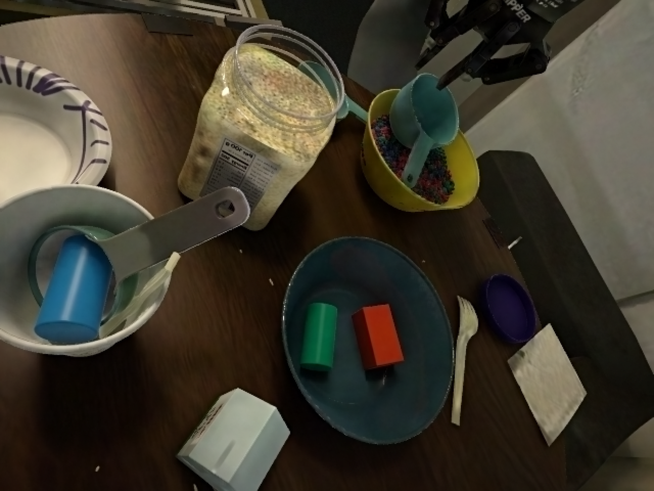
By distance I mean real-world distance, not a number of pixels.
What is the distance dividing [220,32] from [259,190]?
0.279 meters

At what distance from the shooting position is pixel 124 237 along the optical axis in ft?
0.674

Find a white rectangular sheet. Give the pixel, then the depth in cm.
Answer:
(546,370), 50.6 cm

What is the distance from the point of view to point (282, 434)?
0.855 feet

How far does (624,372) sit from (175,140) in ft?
4.699

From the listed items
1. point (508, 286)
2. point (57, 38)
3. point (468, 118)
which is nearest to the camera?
point (57, 38)

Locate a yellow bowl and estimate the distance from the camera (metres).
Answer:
(380,180), 0.448 metres

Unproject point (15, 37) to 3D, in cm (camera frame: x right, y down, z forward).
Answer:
(-28.6, -19.1, 34.7)

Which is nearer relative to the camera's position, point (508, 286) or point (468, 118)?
point (508, 286)

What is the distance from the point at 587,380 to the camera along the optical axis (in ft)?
3.663

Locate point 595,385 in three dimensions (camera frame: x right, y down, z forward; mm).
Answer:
(795, 413, 1118)

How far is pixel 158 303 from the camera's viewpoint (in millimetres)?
200

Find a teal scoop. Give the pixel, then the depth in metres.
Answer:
(413,124), 0.445 metres

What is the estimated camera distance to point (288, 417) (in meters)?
0.326

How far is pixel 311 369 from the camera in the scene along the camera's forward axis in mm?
346

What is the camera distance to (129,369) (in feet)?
0.936

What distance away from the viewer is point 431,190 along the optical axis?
489mm

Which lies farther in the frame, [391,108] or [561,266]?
[561,266]

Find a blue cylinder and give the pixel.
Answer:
(78, 312)

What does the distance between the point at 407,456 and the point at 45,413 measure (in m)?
0.302

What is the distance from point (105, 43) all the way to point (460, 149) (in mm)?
441
